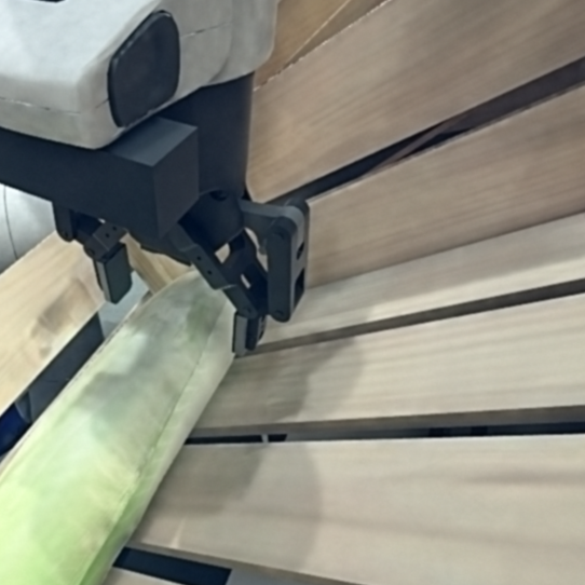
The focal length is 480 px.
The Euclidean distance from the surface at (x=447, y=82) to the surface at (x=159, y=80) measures 0.168 meters.
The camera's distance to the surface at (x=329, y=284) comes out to 0.353 meters.
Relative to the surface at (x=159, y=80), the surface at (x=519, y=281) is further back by 0.117 meters.
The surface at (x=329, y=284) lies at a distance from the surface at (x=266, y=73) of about 0.163 meters.
